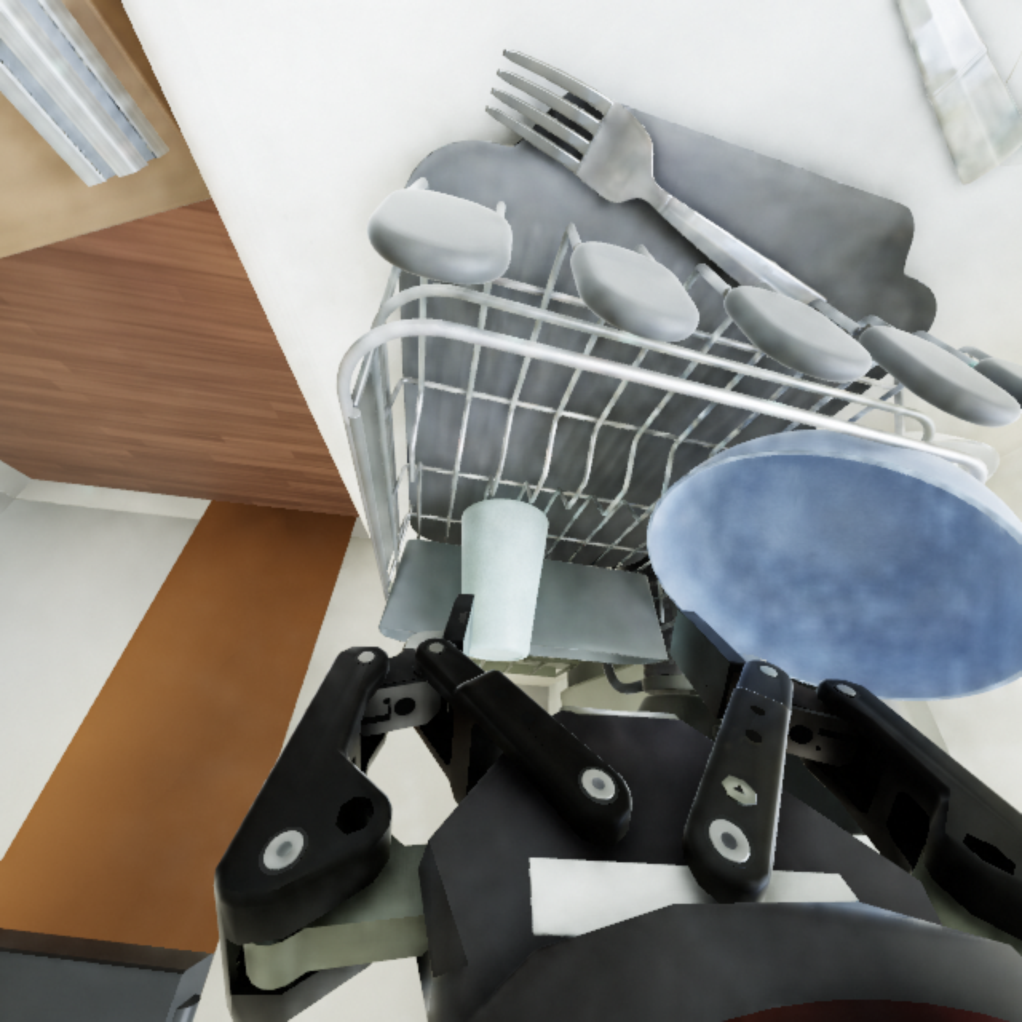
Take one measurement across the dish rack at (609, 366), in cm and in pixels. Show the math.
True size ≈ 26.2 cm
Opposite edges: (346, 435), (927, 332)
Apparent size = √((927 − 346)² + (435 − 332)²) = 590 px
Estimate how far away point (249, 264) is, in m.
0.229
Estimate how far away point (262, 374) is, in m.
1.438
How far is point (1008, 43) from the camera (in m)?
0.140
